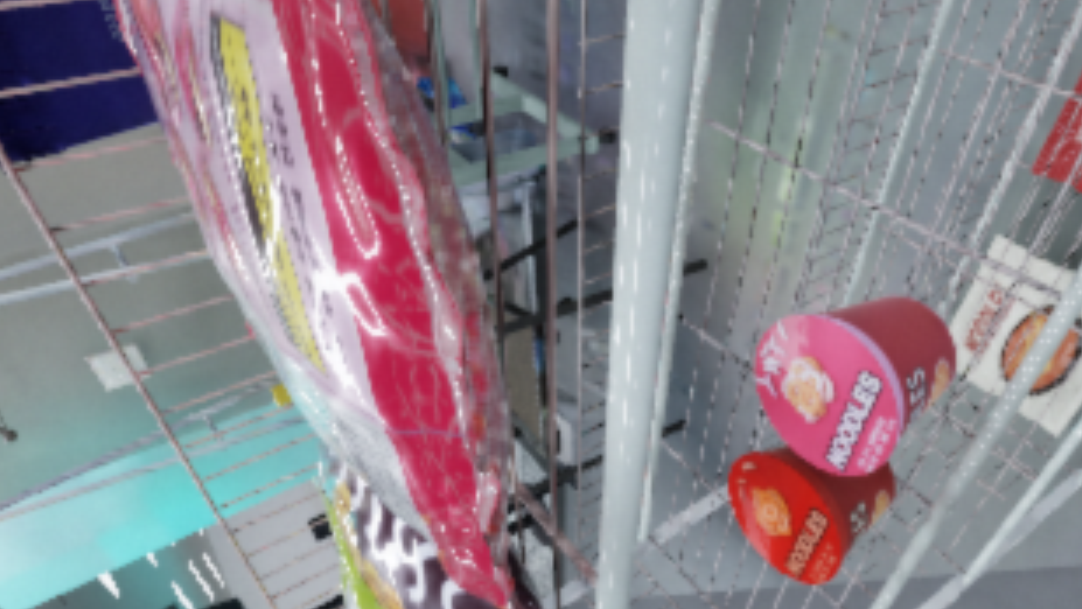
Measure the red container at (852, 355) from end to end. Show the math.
Real size ≈ 10.5 cm
Edges: (784, 437), (920, 301)
Size in pixels = sqrt((920 - 784)^2 + (437 - 301)^2) = 192 px
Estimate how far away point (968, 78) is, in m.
0.867
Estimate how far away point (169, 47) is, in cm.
16.7
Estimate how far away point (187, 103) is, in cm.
16.7
